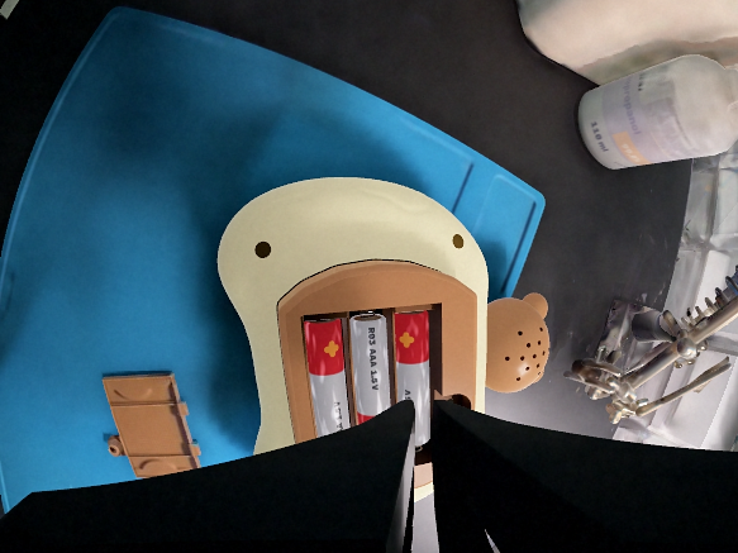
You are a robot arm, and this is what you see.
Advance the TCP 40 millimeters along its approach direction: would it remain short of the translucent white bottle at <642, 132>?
Yes
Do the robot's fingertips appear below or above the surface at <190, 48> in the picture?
Below
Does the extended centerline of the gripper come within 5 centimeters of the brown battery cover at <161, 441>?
No
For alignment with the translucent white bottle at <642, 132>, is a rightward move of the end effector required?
Yes
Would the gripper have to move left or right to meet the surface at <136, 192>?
Left
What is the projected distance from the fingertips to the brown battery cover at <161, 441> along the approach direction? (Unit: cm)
Roughly 3.2 centimeters
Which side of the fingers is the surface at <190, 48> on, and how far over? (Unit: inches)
3.6 inches to the left
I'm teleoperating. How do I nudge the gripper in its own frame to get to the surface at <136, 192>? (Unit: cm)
10.7 centimeters to the left; 6.3 centimeters up; 3.8 centimeters forward
